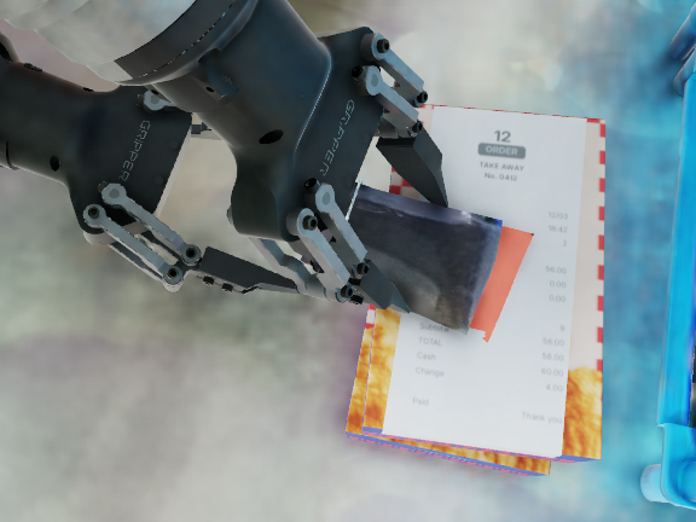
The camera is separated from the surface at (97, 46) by eighteen centimetres.
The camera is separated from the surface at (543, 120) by thirty-eight centimetres.
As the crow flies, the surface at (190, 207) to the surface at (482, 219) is twenty-two centimetres.
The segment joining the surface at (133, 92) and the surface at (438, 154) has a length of fifteen centimetres.
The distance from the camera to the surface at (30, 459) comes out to forty-three centimetres.
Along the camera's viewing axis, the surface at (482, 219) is thirty-five centimetres out.
